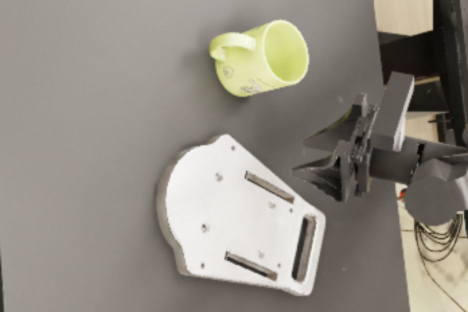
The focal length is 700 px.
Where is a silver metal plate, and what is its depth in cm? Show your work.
Position in the image: (206, 175)
Edges: (227, 281), (251, 153)
Size in pixels = sqrt((251 - 227)^2 + (281 - 153)^2) = 130 px
True size: about 17.3 cm
Distance from the camera = focal length * true size / size in pixels = 700 * 17.3 / 130 = 93.2 cm
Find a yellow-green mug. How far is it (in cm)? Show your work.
Position in the image: (252, 55)
Edges: (216, 70), (306, 46)
Size in pixels = sqrt((306 - 216)^2 + (70 - 46)^2) = 93 px
True size: about 12.5 cm
Distance from the camera = focal length * true size / size in pixels = 700 * 12.5 / 93 = 94.1 cm
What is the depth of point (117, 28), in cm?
85.5
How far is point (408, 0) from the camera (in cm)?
268.5
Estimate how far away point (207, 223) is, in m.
0.89
